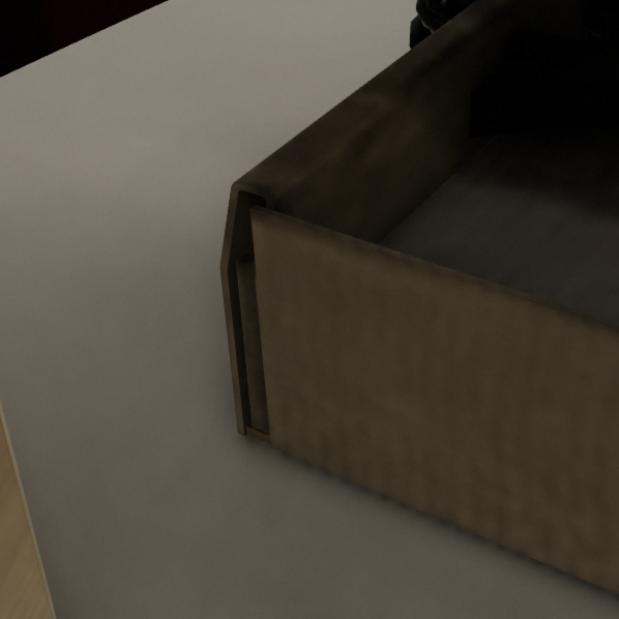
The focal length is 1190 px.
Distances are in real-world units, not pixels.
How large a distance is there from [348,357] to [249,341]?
0.061ft

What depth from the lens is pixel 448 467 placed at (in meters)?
0.159

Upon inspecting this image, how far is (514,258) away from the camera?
0.592 feet

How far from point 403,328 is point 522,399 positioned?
1.7 cm

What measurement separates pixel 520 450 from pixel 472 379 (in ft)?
0.036

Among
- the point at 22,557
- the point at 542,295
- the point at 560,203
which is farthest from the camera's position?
the point at 560,203

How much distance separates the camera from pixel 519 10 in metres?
0.208

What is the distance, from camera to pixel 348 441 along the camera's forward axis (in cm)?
16.8

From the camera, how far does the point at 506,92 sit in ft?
0.659

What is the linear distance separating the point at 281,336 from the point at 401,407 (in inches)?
0.77

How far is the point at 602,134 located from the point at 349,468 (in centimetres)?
8.1

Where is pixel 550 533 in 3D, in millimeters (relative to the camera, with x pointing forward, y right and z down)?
(155, 31, 29)

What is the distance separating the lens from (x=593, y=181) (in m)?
0.198

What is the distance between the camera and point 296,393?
169 mm

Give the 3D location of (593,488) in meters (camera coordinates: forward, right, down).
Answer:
(0.146, 0.034, 0.021)

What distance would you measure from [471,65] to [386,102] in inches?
1.07

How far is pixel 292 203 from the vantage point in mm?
161

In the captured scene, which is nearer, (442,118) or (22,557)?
(22,557)

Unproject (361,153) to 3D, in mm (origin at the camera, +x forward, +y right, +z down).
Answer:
(174, 8, -23)

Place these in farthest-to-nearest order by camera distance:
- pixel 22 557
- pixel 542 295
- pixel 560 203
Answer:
pixel 560 203 > pixel 542 295 > pixel 22 557

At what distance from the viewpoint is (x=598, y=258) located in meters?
0.180

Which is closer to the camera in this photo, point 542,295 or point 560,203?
point 542,295
